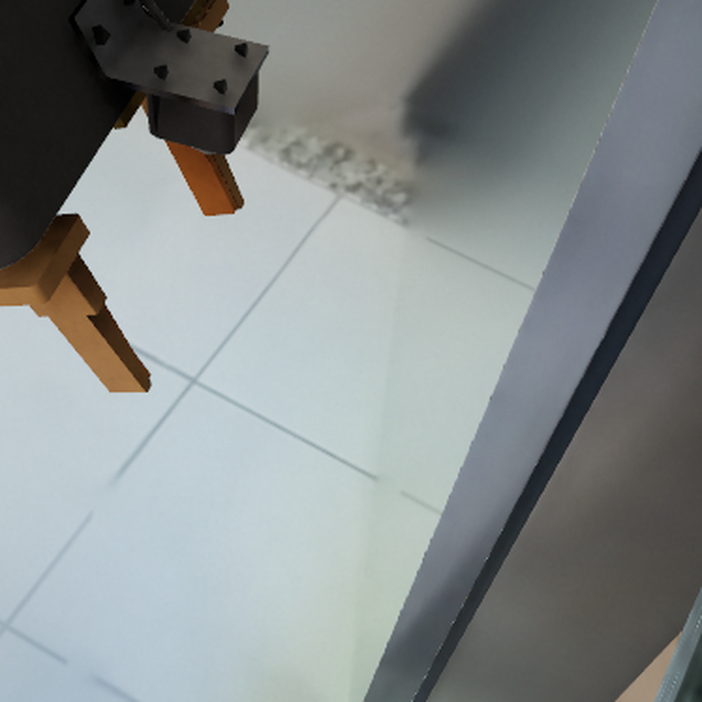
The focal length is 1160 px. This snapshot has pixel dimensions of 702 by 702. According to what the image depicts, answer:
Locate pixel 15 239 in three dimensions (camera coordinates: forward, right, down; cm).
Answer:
(27.1, -7.8, -2.6)

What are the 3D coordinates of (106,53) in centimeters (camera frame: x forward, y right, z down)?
(29.6, -6.2, -7.5)

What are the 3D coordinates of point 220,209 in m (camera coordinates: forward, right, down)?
(0.392, -0.044, -0.047)

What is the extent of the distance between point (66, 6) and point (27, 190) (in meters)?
0.049

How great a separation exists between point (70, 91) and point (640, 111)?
34.4 centimetres

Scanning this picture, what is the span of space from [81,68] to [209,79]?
0.032 m

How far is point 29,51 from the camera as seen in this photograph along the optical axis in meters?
0.274

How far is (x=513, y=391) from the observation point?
754 mm

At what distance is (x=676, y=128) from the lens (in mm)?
557

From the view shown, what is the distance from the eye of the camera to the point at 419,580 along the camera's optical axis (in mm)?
1000

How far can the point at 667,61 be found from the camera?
53.5 cm

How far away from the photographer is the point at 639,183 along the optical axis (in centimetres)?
58.9

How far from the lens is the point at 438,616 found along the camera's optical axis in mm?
1030

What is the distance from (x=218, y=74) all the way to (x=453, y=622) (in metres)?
0.801

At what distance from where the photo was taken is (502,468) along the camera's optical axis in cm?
82.0

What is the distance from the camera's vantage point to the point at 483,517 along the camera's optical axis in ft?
2.878
